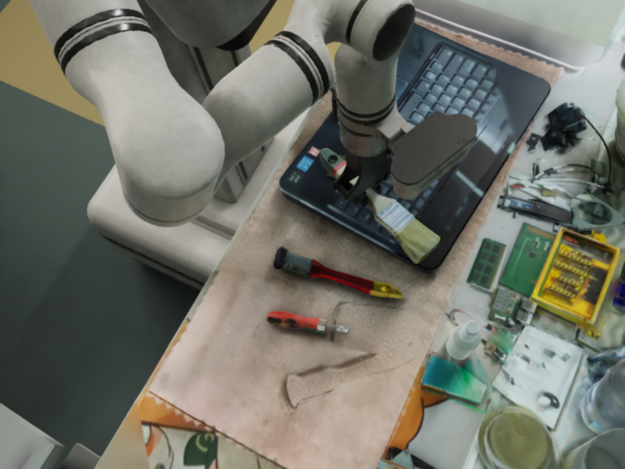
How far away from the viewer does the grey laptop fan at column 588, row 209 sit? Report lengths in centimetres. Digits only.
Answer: 86.3
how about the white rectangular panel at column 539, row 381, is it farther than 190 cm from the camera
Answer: no
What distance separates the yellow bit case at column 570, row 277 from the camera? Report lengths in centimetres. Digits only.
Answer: 82.5
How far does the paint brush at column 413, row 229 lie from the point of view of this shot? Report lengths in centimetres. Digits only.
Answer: 80.7
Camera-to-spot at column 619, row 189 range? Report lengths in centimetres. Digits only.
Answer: 87.3
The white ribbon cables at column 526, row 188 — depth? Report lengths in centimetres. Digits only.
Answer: 88.8
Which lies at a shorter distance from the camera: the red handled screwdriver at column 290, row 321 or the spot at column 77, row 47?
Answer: spot at column 77, row 47
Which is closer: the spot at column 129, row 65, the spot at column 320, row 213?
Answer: spot at column 129, row 65
